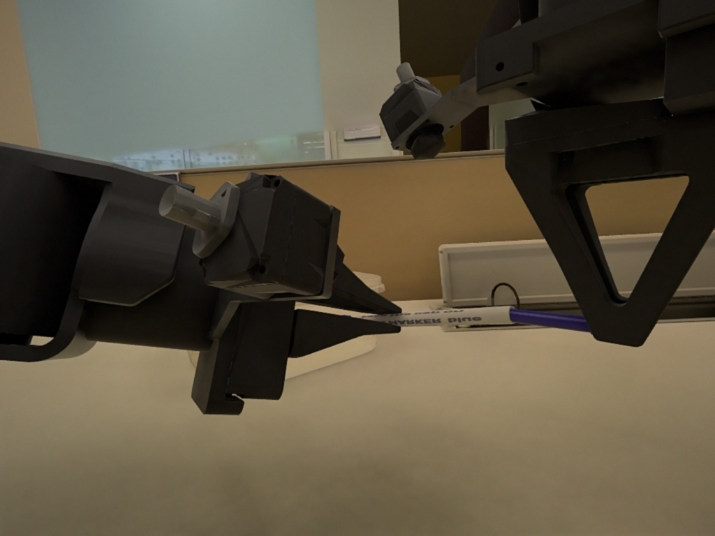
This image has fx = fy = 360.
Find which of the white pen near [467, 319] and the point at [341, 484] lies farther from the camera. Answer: point at [341, 484]
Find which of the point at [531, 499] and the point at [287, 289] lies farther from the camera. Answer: point at [531, 499]
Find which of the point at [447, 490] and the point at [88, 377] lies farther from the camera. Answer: point at [88, 377]
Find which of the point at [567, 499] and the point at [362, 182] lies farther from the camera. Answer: point at [362, 182]
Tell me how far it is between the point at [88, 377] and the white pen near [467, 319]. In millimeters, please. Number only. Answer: 412
